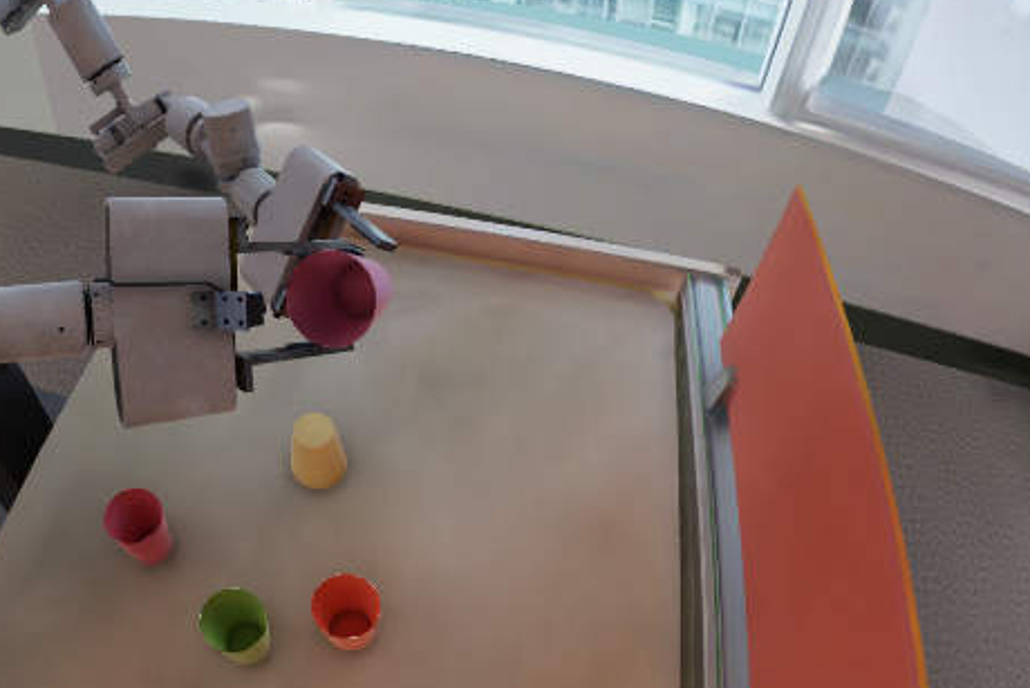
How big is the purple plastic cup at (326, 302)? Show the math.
Physical span ≈ 8.0 cm
Endpoints: (298, 331), (369, 260)
Apparent span = √((369 − 298)² + (331 − 260)²) = 100 px
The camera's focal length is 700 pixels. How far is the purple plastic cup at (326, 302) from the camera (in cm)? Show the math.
Distance = focal length × physical span / apparent span = 700 × 8.0 / 100 = 56.0 cm
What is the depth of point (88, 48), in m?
0.827
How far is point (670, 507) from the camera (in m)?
0.929
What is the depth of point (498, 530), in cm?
87.5
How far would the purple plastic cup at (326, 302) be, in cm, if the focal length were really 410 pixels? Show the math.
Distance = focal length × physical span / apparent span = 410 × 8.0 / 100 = 32.8 cm
